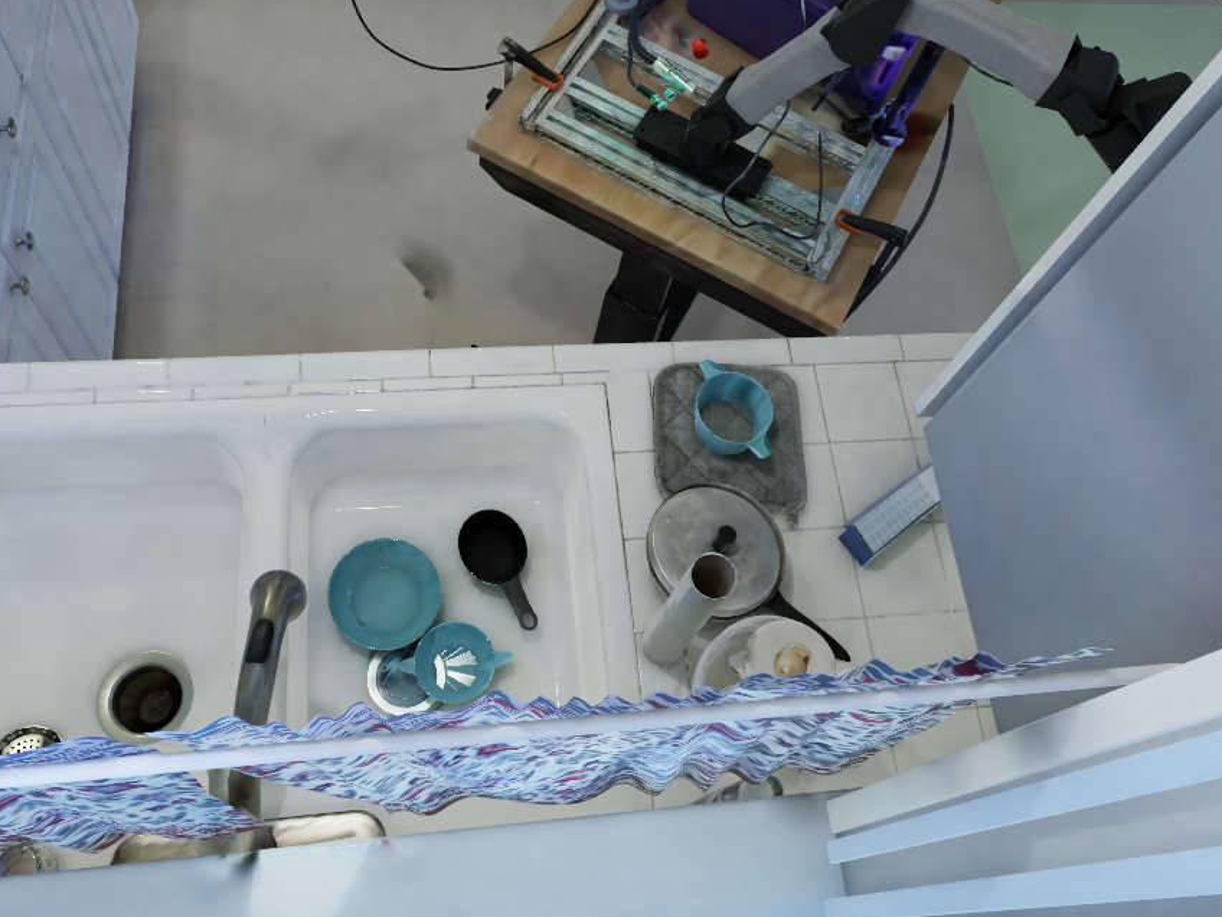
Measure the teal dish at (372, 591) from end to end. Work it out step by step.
True size ~ 14.3 cm
Endpoints: (327, 594), (440, 594)
Size in pixels = 440 - 327 = 113 px
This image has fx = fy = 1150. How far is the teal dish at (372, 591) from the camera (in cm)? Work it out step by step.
Distance from the camera = focal length * true size / size in pixels = 1150 * 14.3 / 113 = 145.5 cm
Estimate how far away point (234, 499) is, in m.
1.509
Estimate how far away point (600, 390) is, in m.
1.448
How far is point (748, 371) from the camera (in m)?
1.482
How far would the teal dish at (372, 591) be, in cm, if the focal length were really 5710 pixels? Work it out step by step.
Distance from the camera = focal length * true size / size in pixels = 5710 * 14.3 / 113 = 722.6 cm
